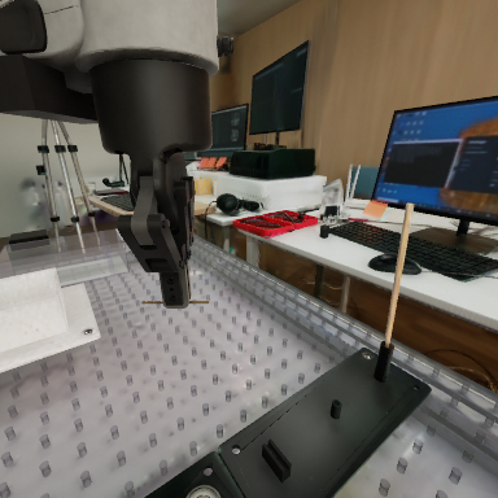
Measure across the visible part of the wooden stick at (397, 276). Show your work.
Real size ~ 13.4 cm
Edges: (386, 346), (410, 203)
Apparent size = sqrt((410 - 386)**2 + (346 - 203)**2) = 145 px
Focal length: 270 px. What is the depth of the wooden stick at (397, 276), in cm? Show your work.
Depth = focal length * real size / apparent size = 270 * 13.4 / 145 = 25.0 cm
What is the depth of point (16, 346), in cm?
32.0
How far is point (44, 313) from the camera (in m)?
0.327
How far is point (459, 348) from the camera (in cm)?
139.5
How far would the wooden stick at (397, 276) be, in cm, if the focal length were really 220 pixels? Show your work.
Depth = focal length * real size / apparent size = 220 * 13.4 / 145 = 20.3 cm
